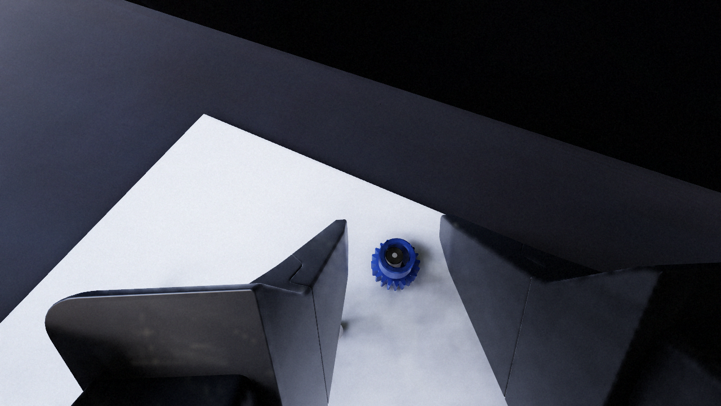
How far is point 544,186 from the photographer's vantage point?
16.7 cm

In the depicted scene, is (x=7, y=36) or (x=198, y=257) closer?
(x=198, y=257)

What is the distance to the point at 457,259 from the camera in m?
0.09

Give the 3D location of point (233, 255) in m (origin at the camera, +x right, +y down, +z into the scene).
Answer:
(-0.064, 0.026, 0.148)

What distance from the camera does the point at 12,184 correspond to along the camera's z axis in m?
0.18

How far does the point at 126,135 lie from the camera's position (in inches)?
7.69

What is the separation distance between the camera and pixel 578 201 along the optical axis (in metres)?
0.16

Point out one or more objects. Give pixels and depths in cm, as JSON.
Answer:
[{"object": "small blue gear", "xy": [406, 274], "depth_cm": 13.0}]

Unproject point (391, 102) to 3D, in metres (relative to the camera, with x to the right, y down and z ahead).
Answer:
(0.022, -0.069, 0.201)

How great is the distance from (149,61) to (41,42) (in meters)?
0.11

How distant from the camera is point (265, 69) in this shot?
0.723 feet

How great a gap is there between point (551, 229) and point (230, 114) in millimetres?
210

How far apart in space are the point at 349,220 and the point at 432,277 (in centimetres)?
5.1

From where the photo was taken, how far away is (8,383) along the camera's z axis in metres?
0.13

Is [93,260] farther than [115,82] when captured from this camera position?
No

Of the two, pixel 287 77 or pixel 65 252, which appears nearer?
pixel 65 252

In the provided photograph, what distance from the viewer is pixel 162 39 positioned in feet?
0.79

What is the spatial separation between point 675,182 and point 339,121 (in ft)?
0.65
